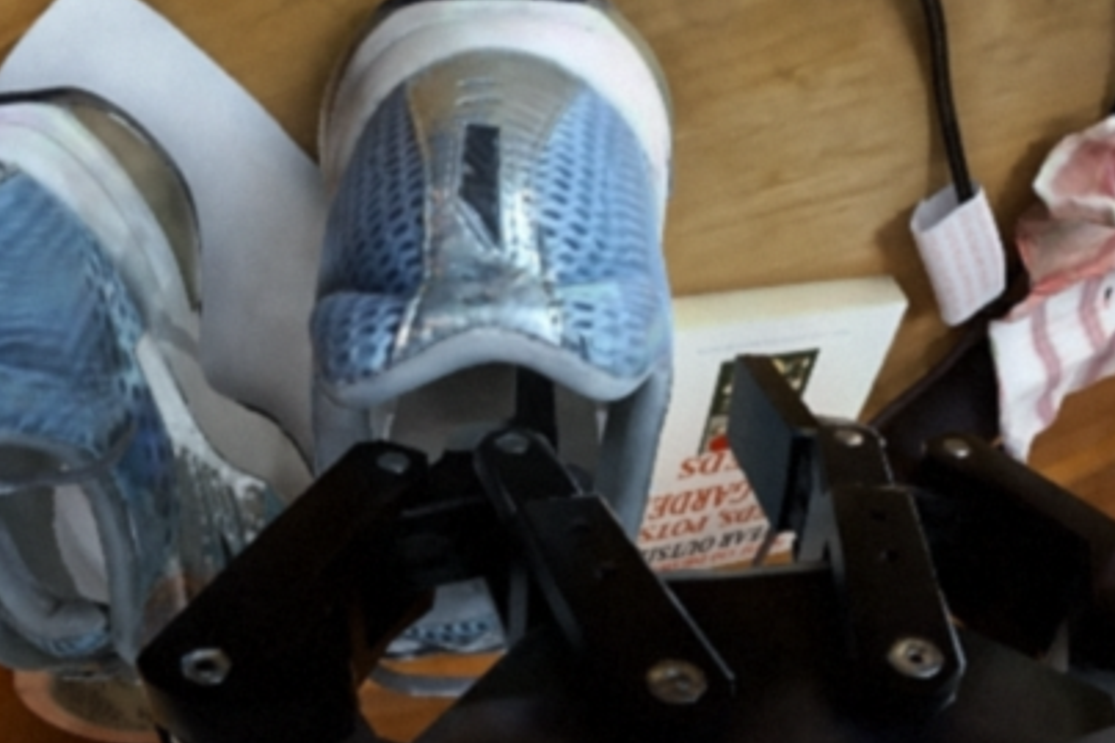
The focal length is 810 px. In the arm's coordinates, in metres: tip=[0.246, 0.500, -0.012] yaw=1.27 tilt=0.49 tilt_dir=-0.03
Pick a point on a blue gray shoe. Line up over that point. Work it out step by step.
Blue gray shoe: pixel (31, 520)
Spot straight below the gripper: (631, 368)
Error right in the image ≈ -0.176 m
Error up in the image ≈ -0.076 m
Image right, in the arm's axes = (cos(yaw), sin(yaw)) = (cos(1.27), sin(1.27)) = (0.296, 0.955)
Image up, in the arm's axes = (-sin(yaw), cos(yaw)) = (-0.955, 0.296)
Move = error right × image right + error up × image up = -0.176 × (0.296, 0.955) + (-0.076) × (-0.955, 0.296) = (0.020, -0.191) m
Target = tip + move = (0.246, 0.500) + (0.020, -0.191) = (0.266, 0.309) m
Length of the move = √(0.020² + (-0.191)²) = 0.192 m
Lined up before the move (within 0.02 m)? 0.192 ≥ 0.02, so no
